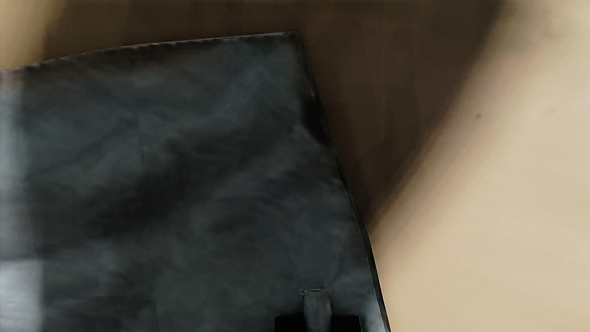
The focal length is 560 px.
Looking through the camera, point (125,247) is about 7 inches away.
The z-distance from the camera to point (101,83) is 6 inches.
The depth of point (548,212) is 8 inches.
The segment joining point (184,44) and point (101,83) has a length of 1 inch.
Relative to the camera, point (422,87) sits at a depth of 8 inches.
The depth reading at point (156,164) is 7 inches.
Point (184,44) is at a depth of 6 inches.
